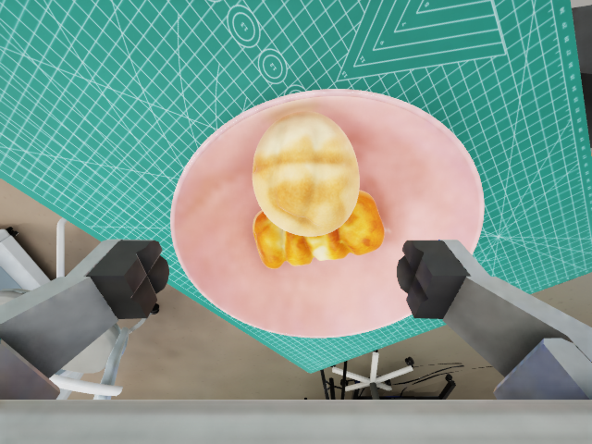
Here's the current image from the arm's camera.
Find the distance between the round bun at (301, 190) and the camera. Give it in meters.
roughly 0.144 meters
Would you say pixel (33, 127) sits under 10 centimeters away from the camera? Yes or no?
no
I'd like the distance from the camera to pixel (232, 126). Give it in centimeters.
roughly 12.3 centimeters
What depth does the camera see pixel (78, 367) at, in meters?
roughly 1.090 meters
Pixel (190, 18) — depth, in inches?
roughly 6.8 inches
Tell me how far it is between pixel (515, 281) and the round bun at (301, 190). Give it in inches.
roughly 13.5 inches
